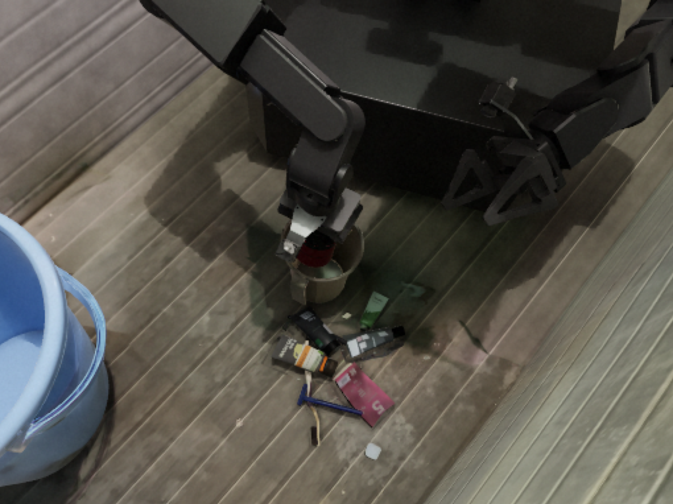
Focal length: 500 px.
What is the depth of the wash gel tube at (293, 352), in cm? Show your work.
True span ≈ 8.8 cm
Opposite edges: (277, 345), (321, 364)
Span in pixels = sqrt((321 - 277)^2 + (364 - 345)^2) = 48 px
Distance = focal length * true span / span in pixels = 500 * 8.8 / 48 = 91.7 cm
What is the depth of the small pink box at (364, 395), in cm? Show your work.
True span ≈ 10.6 cm
Opposite edges: (341, 369), (381, 414)
Span in pixels = sqrt((381 - 341)^2 + (414 - 369)^2) = 60 px
Distance = focal length * true span / span in pixels = 500 * 10.6 / 60 = 88.3 cm
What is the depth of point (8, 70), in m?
0.81
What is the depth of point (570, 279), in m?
0.96
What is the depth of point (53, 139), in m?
0.96
